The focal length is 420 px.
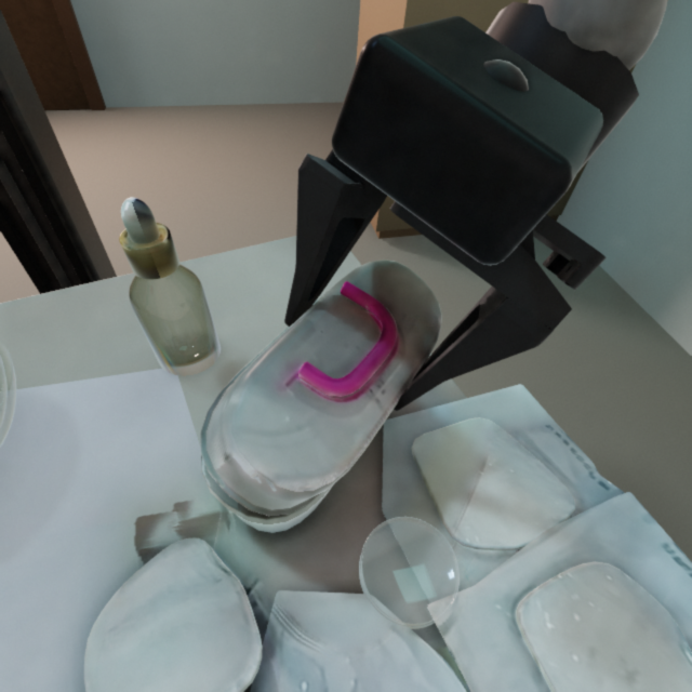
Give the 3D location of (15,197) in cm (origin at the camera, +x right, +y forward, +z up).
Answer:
(-46.7, 59.6, 21.0)

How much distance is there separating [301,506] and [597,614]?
146mm

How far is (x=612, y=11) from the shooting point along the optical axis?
0.117 meters

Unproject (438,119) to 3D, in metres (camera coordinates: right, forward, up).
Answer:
(0.015, 0.069, 0.037)

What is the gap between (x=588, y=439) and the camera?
1131mm

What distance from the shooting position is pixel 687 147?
1.285m

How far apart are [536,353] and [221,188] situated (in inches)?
57.63

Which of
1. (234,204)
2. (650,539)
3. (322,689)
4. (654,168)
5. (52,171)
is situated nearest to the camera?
(322,689)

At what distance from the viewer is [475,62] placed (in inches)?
3.01

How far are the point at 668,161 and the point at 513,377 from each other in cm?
87.0

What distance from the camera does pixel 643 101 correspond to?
54.95 inches

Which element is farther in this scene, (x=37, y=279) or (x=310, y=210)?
(x=37, y=279)

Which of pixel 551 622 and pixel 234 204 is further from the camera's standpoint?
pixel 234 204

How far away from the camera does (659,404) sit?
4.015ft

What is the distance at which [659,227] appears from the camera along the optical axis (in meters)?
1.407

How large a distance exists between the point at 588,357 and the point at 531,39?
1402 millimetres

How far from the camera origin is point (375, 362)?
186 mm
